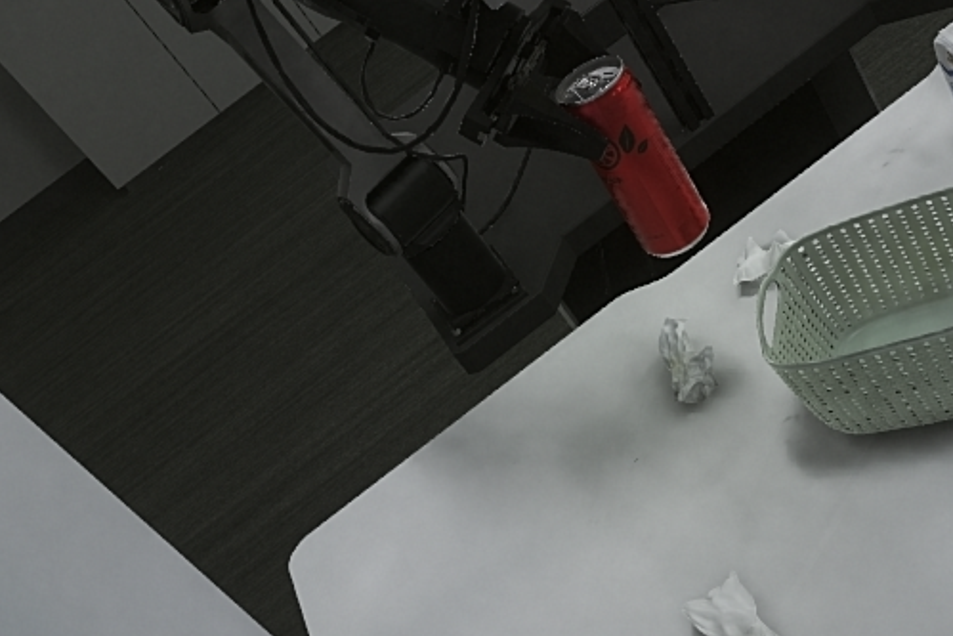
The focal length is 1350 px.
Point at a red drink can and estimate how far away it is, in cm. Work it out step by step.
Location: (633, 140)
Edges: (581, 64), (685, 250)
Apparent span = sqrt((685 - 581)^2 + (250 - 64)^2) = 213 px
True span: about 15.3 cm
Distance = focal length * true span / apparent span = 1350 * 15.3 / 213 = 97.0 cm
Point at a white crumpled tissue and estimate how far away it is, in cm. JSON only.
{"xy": [698, 381], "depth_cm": 108.0}
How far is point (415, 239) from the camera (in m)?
1.26
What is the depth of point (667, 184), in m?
0.96
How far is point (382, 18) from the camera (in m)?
0.92
